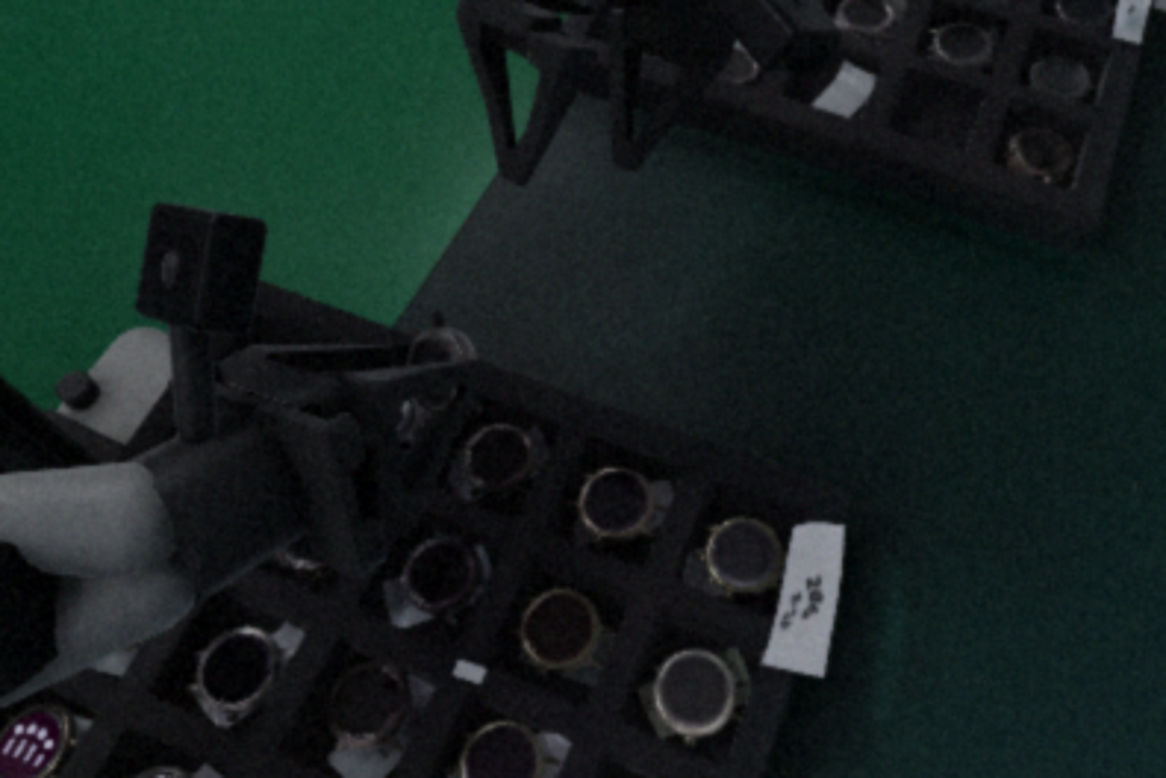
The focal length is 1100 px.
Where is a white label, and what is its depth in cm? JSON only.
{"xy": [805, 614], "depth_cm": 53.0}
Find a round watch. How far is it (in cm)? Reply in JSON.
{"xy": [434, 576], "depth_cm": 56.1}
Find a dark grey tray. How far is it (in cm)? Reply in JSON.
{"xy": [923, 128], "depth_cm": 73.2}
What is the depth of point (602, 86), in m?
0.75
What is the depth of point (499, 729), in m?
0.52
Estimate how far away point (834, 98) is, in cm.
74.5
